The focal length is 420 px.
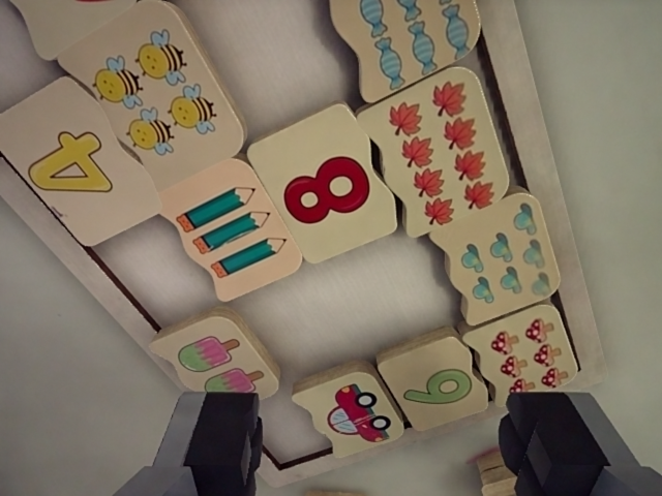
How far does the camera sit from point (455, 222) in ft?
0.355

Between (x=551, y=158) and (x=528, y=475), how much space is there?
7.2 centimetres

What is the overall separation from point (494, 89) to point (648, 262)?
7.4 cm

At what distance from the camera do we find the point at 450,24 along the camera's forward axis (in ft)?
0.285

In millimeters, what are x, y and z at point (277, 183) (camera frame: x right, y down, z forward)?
(-13, -16, 103)

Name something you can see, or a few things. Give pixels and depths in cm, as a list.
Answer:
- picture tile (438, 146): 9.9 cm
- number tile (410, 369): 13.2 cm

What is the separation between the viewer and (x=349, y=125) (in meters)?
0.096

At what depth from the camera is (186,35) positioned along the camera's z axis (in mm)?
87

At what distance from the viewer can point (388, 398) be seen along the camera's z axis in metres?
0.140

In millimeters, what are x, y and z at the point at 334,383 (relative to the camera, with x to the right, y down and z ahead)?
(1, 44, 134)

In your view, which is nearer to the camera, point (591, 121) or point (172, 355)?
point (591, 121)

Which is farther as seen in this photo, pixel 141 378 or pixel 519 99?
pixel 141 378

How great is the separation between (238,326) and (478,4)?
0.332 feet

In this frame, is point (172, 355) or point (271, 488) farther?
point (271, 488)

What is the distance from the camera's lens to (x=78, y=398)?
0.149m

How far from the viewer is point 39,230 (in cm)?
11.2

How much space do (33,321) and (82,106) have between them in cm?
7.8

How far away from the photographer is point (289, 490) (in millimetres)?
175
